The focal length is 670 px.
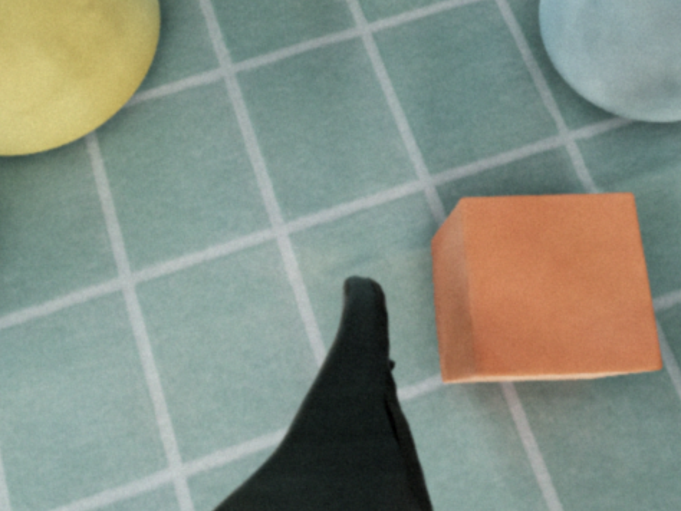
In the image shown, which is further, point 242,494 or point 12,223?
point 12,223

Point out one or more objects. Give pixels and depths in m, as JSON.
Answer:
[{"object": "orange block", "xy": [530, 267], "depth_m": 0.131}]

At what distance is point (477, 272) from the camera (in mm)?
131

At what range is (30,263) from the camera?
16.5cm

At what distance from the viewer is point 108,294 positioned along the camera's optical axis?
0.163 meters

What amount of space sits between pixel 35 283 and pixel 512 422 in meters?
0.119

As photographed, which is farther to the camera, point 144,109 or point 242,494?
point 144,109

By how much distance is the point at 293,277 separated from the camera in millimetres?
165

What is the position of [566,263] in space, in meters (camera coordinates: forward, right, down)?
(0.132, 0.044, 0.001)

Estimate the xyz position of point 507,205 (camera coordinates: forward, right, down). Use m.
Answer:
(0.134, 0.033, -0.010)

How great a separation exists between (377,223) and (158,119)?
0.209ft

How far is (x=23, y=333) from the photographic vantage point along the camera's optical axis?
0.160 meters

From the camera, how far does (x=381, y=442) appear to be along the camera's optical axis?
0.074 m

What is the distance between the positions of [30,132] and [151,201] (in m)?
0.033

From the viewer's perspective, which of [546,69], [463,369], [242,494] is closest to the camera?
[242,494]

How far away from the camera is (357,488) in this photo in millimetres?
64

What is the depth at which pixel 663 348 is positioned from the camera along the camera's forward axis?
0.539 feet

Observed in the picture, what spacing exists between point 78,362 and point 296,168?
7.1 centimetres
